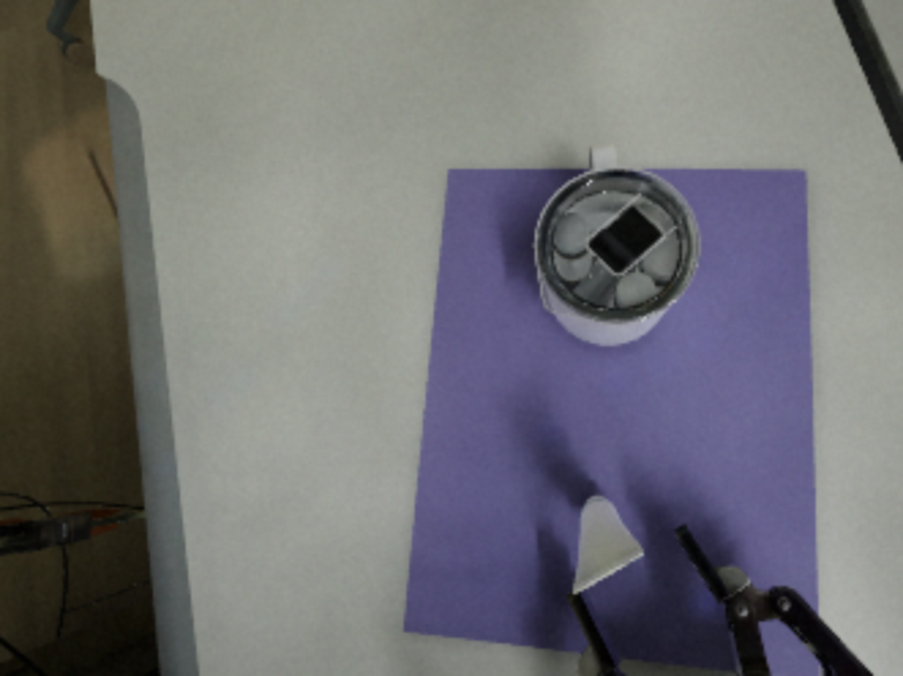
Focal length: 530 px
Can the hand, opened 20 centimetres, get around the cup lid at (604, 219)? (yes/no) yes
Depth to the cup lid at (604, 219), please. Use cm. roughly 29 centimetres
